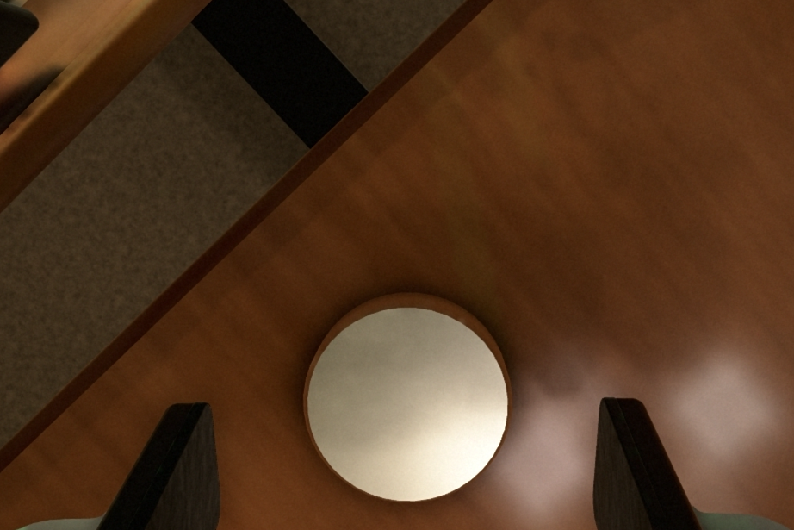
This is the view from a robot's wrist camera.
1. Going 2 cm along the direction the fingers point: short of the spot at (759,232) still? (yes/no)
yes
2. Going 2.4 cm along the direction the fingers point: short of the cream jar lid still? (yes/no)
no
3. Going 3.2 cm along the direction the fingers point: short of the spot at (480,409) still? (yes/no)
no
4. hand lined up w/ the spot at (759,232) to within 4 cm? (yes/no)
no
5. How much lateral travel brings the tool tip in line with the cream jar lid, in cm?
0.5 cm to the right
